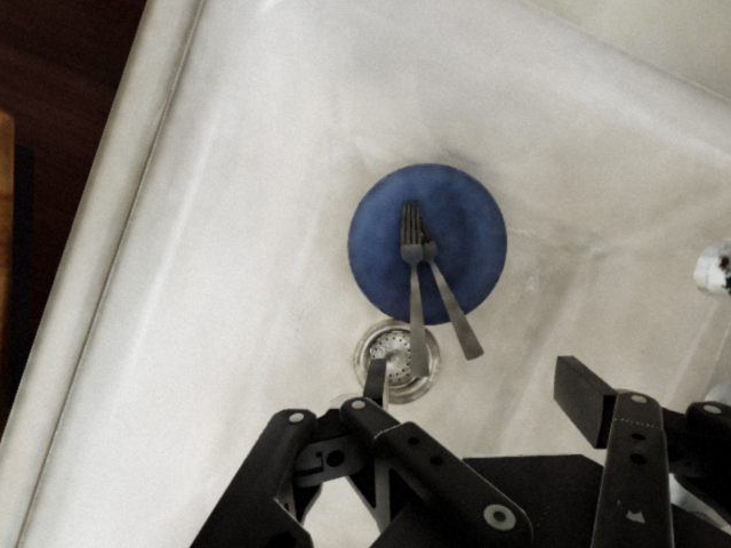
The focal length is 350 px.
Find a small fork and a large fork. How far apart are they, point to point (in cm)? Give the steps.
Small fork: pixel (452, 308), depth ≈ 39.1 cm
Large fork: pixel (410, 251), depth ≈ 42.3 cm
Offset in the image plane ≈ 8.2 cm
Depth offset = 42.3 - 39.1 = 3.2 cm
Total distance = √(offset in the image plane² + depth offset²) = √(8.2² + 3.2²) = 8.8 cm
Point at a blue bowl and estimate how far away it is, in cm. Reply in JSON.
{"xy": [438, 190], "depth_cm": 41.1}
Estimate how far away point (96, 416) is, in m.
0.24
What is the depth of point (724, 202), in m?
0.28
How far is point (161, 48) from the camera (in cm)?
24.0
